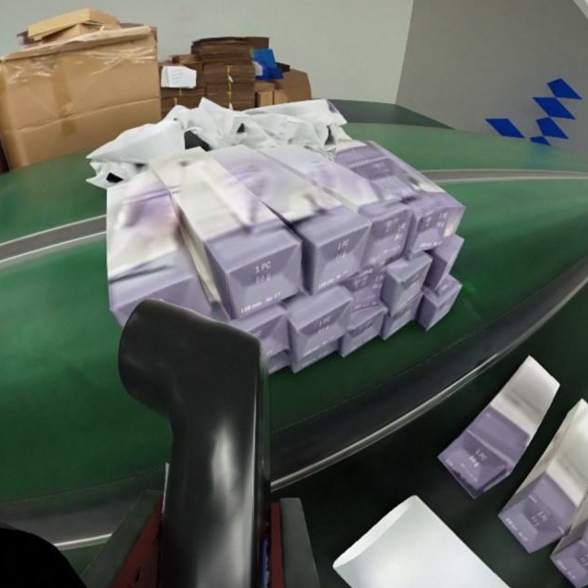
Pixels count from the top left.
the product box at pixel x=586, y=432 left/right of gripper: right
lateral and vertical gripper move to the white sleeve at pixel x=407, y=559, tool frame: 3.4 inches right, 3.2 inches down
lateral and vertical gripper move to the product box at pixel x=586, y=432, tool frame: 12.1 inches right, 2.6 inches down
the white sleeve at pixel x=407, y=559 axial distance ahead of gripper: 2.4 inches
